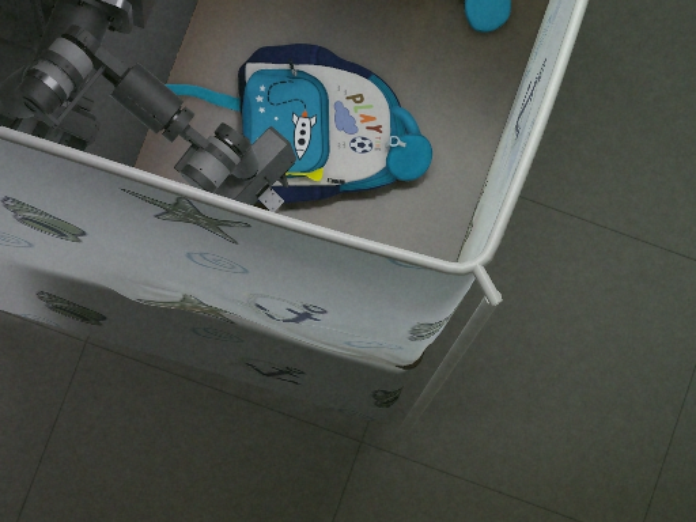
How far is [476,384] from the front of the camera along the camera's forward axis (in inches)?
203.63

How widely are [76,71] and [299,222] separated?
1.666 ft

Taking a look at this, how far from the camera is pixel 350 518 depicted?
5.106 metres

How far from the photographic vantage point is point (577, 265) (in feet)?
17.161

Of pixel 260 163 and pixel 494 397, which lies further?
pixel 494 397

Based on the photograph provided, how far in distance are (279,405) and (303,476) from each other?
15.3 cm

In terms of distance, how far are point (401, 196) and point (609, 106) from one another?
96.3 centimetres

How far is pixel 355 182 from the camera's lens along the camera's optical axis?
4.421 m

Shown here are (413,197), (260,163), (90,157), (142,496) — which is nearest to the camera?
(90,157)

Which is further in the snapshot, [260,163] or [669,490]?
[669,490]

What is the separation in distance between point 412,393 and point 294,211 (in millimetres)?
820

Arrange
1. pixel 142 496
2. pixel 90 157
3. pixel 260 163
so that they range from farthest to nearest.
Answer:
pixel 142 496, pixel 260 163, pixel 90 157

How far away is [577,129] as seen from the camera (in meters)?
5.285

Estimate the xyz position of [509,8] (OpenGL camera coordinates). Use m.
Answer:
(0.291, 0.455, -4.527)

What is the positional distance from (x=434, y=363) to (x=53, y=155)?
187.0 centimetres

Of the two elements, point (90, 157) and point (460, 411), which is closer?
point (90, 157)

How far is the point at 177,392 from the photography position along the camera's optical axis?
5.133m

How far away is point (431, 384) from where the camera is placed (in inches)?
167.30

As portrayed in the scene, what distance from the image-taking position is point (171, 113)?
3.767m

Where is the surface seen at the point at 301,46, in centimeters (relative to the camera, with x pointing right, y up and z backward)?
(-8.4, 38.2, -448.0)

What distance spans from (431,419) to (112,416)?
25.75 inches

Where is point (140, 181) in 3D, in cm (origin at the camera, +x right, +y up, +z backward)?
(-28.3, 10.9, -342.9)

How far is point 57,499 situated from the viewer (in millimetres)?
5079
